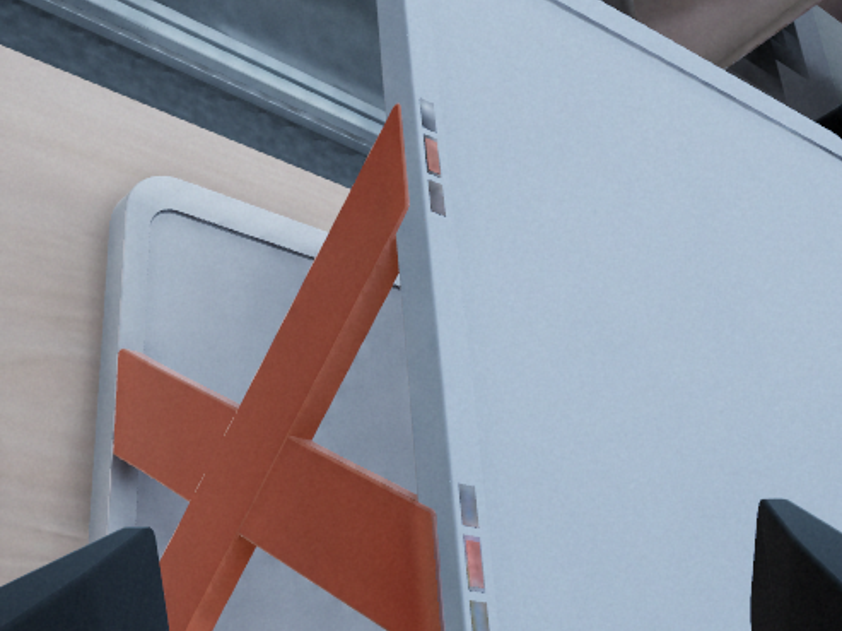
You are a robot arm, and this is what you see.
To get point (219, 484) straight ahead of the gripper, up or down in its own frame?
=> down
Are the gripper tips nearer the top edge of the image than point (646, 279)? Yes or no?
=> no
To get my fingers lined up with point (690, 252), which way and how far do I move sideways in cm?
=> right: 5.4
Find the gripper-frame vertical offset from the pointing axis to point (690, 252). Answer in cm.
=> down: 7.7
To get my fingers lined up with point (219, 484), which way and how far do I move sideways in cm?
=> left: 8.2
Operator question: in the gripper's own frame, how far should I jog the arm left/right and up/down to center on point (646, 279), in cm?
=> right: 3.8; down: 7.5
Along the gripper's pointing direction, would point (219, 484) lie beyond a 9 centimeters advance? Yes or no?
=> yes
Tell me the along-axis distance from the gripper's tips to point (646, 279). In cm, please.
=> 24.1
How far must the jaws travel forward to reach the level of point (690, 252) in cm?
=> 26.6
